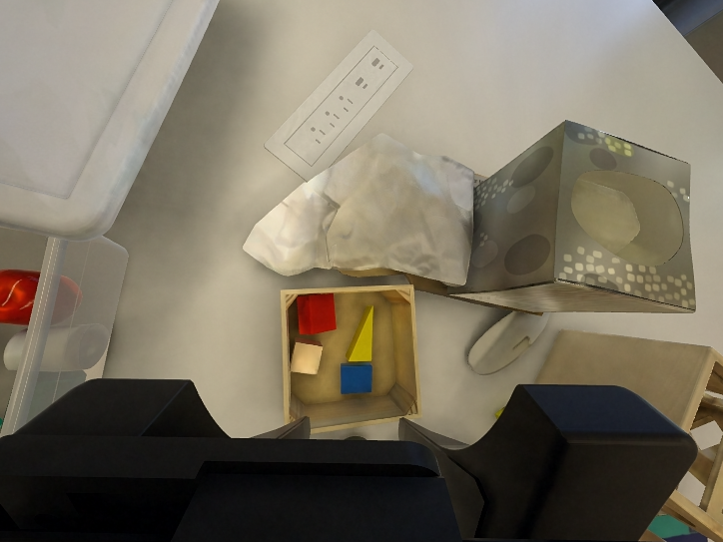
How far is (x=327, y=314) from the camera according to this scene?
0.279m

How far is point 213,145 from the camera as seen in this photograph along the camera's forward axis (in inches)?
11.72

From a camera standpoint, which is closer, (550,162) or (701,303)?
(550,162)

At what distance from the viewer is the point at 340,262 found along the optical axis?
27.7 centimetres

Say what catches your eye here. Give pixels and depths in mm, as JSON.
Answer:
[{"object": "yellow block", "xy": [358, 351], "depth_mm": 284}, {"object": "red toy", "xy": [314, 305], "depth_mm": 269}, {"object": "crumpled sheet", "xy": [377, 206], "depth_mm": 270}, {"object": "blue block", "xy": [361, 380], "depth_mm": 292}, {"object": "silver tissue box", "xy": [546, 234], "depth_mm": 181}, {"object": "wooden cube", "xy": [308, 359], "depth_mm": 268}]

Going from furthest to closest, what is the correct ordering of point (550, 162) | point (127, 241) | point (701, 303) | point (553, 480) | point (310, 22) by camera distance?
point (701, 303), point (310, 22), point (127, 241), point (550, 162), point (553, 480)

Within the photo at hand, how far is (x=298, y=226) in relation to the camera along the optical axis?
0.266 meters

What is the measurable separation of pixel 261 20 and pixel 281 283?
0.323m

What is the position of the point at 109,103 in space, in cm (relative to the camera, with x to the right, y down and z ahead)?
(-17.8, -11.8, 18.3)

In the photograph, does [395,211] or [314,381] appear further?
[314,381]

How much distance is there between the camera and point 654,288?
18.0 cm

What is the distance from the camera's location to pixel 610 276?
0.174m

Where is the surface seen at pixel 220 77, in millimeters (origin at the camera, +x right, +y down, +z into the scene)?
(-166, -224, 307)

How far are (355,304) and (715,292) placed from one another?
62.3cm

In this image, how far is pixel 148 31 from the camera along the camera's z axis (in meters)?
0.203

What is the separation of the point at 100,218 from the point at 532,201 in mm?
291

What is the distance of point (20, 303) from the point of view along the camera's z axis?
0.200m

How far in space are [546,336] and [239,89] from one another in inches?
20.04
